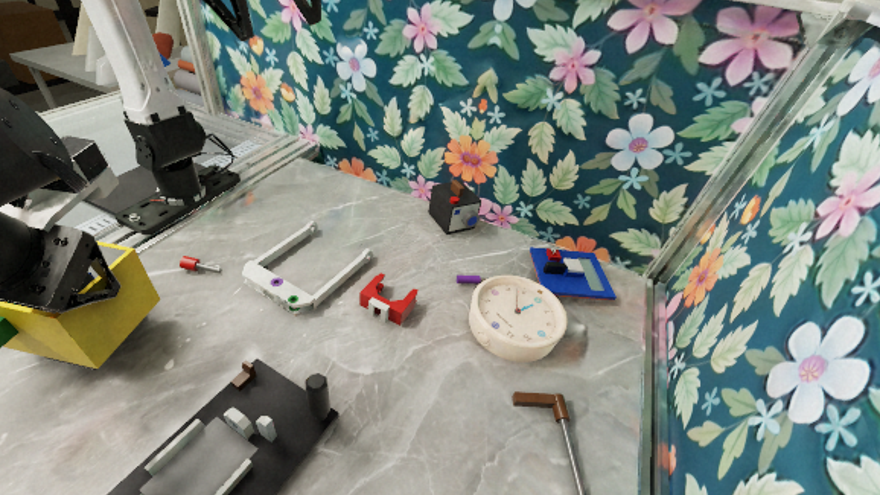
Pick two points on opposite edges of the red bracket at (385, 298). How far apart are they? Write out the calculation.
Physical size ≈ 7.1 cm
Edge pixels: (364, 289), (411, 310)
Size in pixels = √((411 − 364)² + (310 − 289)²) = 51 px
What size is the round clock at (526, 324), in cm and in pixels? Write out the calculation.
Physical size ≈ 11.9 cm
Edge pixels: (472, 297), (558, 340)
Size in pixels = √((558 − 472)² + (340 − 297)²) = 96 px
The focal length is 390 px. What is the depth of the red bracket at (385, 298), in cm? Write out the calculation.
Depth = focal length × physical size / size in pixels = 390 × 7.1 / 51 = 54.3 cm
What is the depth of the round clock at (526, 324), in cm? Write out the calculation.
Depth = focal length × physical size / size in pixels = 390 × 11.9 / 96 = 48.3 cm
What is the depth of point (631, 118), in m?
0.580
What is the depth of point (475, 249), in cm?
65.3
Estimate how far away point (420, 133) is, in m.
0.752
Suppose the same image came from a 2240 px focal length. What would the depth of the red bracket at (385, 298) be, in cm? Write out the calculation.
Depth = focal length × physical size / size in pixels = 2240 × 7.1 / 51 = 311.8 cm
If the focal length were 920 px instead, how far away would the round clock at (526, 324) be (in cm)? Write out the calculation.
Depth = focal length × physical size / size in pixels = 920 × 11.9 / 96 = 114.0 cm
